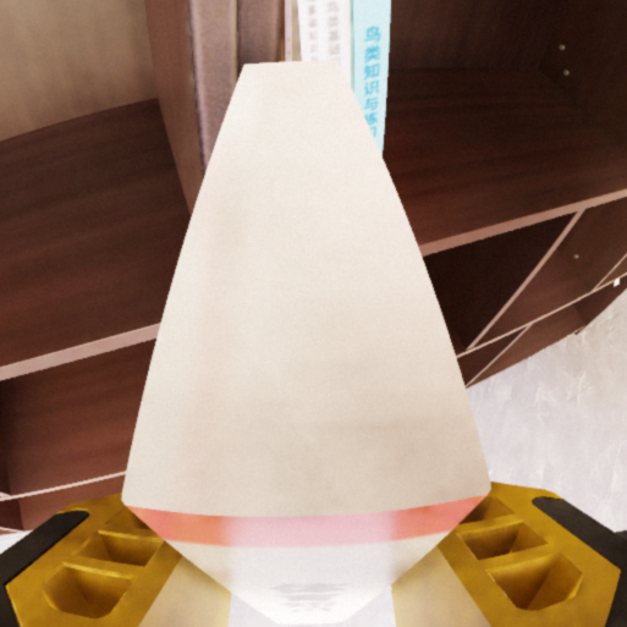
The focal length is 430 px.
Find the difference in distance from the camera, point 22,465 versus point 339,191. In inches, please. Round it. Don't use digits.
=> Nineteen inches
At what distance from the camera does point 583,136 appear? In inches, please. Round it. Don't use digits.
=> Nineteen inches
Tell me: the white book located at 252,480 or point 36,318, which is nearer the camera?
=> The white book located at 252,480
